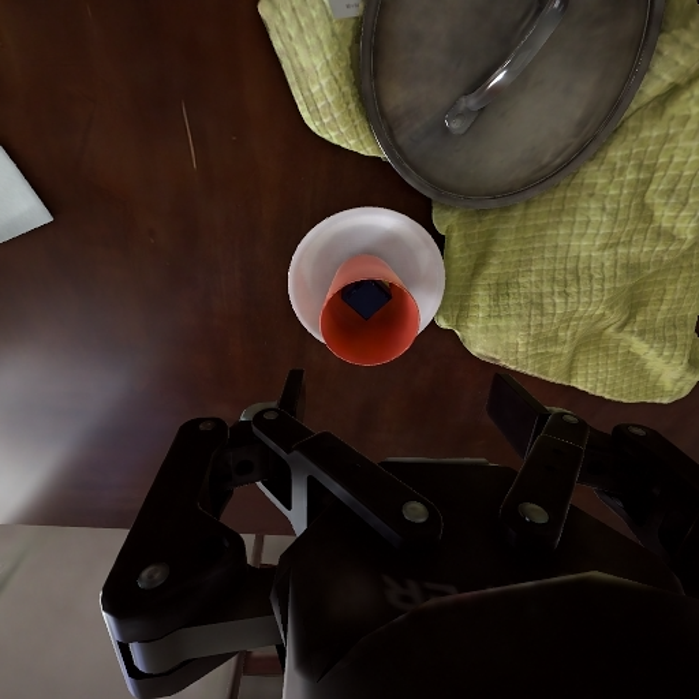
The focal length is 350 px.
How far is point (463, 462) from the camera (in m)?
0.101
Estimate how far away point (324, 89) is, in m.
0.242
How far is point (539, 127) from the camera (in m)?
0.255
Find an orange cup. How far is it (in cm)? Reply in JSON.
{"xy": [348, 328], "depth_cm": 31.9}
